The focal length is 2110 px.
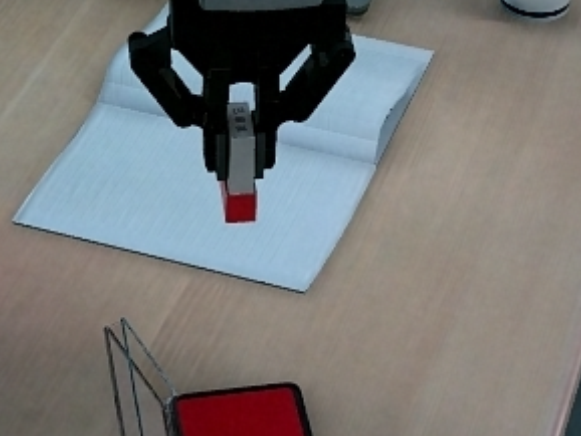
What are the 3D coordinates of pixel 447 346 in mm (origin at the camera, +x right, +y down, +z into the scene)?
(101, 83, 1355)

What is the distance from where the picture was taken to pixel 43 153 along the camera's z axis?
1.503 metres

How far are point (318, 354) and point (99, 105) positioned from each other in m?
0.305

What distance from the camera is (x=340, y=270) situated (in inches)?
55.55

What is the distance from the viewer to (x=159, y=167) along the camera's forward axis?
4.881 feet

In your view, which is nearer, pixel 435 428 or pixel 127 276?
pixel 435 428

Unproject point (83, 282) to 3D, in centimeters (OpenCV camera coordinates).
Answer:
(-13.7, 4.2, 139.6)

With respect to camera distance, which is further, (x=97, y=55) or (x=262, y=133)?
(x=97, y=55)

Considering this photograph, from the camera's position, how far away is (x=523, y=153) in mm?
1515

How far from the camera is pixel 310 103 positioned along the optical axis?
121.3 centimetres

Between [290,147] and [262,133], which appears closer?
[262,133]

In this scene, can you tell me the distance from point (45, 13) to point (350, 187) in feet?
1.046

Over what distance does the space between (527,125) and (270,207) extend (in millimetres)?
215

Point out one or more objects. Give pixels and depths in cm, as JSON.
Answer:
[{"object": "rectangular stamp", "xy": [234, 191], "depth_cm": 124.3}]

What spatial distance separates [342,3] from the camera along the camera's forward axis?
1.088 metres

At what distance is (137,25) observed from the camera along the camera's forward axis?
5.354 ft

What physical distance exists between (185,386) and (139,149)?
0.242 meters

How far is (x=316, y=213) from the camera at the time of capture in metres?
1.451
